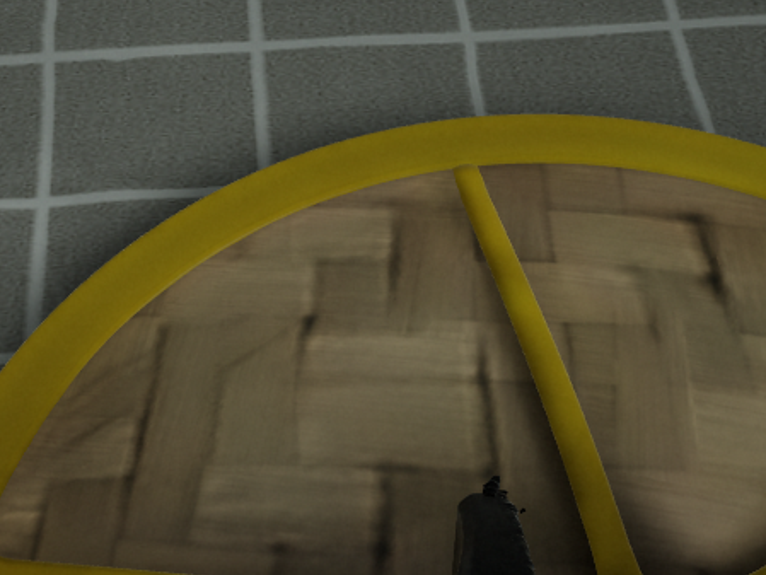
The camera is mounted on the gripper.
The alignment correction needed for the spot at pixel (667, 166) in the gripper's own frame is 0.025 m to the right and 0.031 m up.
The approach depth from the fingertips to the spot at pixel (667, 166) is about 0.081 m.
